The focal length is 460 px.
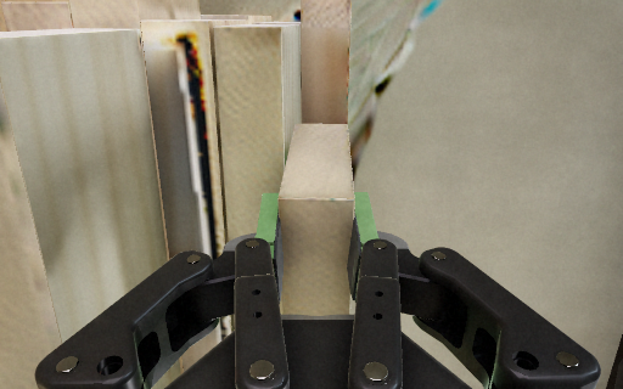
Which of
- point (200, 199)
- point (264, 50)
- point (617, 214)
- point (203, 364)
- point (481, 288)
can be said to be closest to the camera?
point (203, 364)

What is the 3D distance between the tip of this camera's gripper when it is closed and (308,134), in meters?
0.052

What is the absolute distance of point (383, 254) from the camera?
149 millimetres

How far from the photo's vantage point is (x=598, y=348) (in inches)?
17.72

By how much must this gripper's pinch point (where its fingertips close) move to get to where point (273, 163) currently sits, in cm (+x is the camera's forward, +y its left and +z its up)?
(0.9, 1.9, 2.3)

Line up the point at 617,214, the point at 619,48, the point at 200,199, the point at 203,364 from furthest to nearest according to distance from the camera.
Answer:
the point at 617,214
the point at 619,48
the point at 200,199
the point at 203,364

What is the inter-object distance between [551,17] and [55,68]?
34.7 cm

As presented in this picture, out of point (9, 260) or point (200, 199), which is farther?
point (200, 199)

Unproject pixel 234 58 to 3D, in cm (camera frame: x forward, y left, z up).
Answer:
(19.3, 3.2, 5.7)

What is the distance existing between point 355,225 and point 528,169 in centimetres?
28.0

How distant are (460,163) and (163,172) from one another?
266 millimetres

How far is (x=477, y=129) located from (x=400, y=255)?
25.8 centimetres

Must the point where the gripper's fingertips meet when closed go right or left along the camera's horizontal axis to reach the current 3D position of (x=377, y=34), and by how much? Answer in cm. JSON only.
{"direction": "right", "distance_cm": 5.0}

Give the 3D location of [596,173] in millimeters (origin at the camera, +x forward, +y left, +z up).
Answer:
(388, -241, 18)

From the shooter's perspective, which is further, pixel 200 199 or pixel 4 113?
pixel 200 199

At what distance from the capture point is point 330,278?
0.610ft

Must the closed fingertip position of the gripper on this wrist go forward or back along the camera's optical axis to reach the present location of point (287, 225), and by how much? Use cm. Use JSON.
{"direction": "back", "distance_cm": 2.4}

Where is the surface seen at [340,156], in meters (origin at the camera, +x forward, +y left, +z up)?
(0.206, -0.013, 0.017)

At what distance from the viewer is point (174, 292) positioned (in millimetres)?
136

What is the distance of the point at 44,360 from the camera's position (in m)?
0.111

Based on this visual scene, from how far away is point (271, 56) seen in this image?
192 millimetres

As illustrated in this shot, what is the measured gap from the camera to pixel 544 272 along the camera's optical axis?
42.4 cm

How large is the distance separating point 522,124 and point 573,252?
5.21 inches

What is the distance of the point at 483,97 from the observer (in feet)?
1.217

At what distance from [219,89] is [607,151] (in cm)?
33.9

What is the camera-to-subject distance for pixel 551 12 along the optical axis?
1.134 feet
